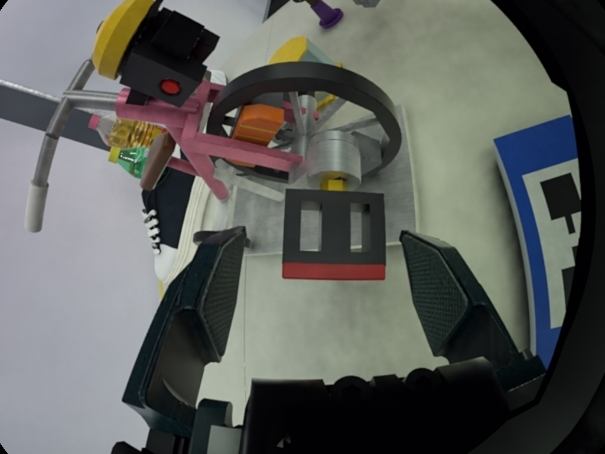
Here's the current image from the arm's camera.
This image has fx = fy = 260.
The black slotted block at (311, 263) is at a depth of one hundred eight millimetres.
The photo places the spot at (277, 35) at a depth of four hundred forty-five millimetres.
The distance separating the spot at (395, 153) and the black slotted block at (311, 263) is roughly one hundred six millimetres.
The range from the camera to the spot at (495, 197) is one hundred forty-six millimetres.
